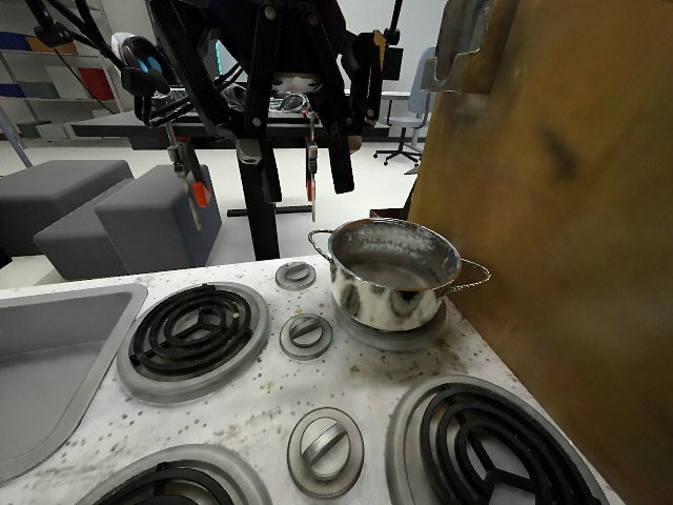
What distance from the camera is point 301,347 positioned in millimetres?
230

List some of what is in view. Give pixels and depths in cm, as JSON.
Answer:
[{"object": "silver pot", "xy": [368, 263], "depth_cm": 31.8}, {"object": "hob knob", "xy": [310, 329], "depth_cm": 23.9}]

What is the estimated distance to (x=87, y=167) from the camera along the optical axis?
145.4 centimetres

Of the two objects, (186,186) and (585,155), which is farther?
(186,186)

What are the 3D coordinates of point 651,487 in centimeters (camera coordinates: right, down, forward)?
(18.3, 13.7, 14.3)

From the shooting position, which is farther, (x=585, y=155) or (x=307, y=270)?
(x=307, y=270)

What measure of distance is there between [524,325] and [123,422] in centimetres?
32.5

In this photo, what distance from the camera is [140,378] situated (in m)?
0.20

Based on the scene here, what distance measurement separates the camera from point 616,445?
0.16 m

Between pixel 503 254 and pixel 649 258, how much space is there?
90 mm

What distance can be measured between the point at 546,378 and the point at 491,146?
0.654ft

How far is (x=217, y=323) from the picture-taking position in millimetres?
250

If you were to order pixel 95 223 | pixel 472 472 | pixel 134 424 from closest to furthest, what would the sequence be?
1. pixel 472 472
2. pixel 134 424
3. pixel 95 223

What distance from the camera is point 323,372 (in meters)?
0.22

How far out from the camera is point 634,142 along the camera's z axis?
0.14 metres

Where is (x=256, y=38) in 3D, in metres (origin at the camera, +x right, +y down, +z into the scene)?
(-0.044, -0.116, 0.133)

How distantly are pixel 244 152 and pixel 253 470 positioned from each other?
7.95 inches

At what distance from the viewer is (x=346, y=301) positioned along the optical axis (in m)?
0.23
